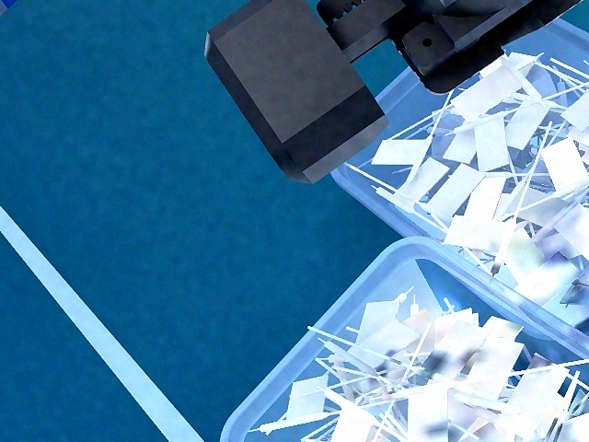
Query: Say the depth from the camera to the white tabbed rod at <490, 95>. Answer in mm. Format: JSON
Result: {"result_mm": 502}
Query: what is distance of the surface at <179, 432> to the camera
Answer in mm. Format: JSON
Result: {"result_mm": 605}
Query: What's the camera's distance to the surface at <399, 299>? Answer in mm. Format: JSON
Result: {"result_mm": 518}
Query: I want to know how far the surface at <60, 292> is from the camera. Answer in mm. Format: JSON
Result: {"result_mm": 699}
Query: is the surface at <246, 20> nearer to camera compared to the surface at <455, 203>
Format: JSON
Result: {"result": true}
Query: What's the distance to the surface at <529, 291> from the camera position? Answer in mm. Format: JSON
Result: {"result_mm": 524}
